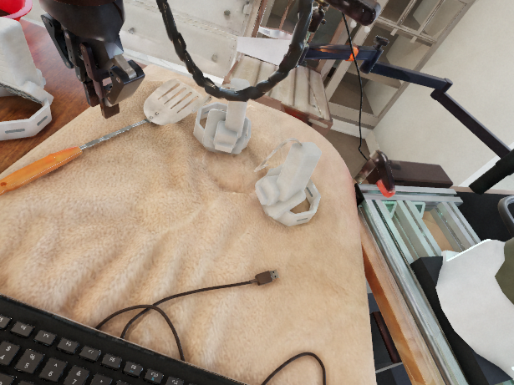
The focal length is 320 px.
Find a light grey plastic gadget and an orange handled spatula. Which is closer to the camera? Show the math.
Light grey plastic gadget: pixel (13, 58), depth ≈ 37.8 cm
Orange handled spatula: pixel (154, 113), depth ≈ 50.9 cm
Depths: 37.8 < 50.9
Answer: light grey plastic gadget
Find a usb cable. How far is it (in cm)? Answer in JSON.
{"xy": [268, 276], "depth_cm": 39.7}
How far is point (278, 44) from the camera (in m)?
1.518
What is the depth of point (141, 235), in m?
0.380
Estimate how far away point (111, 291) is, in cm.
32.6
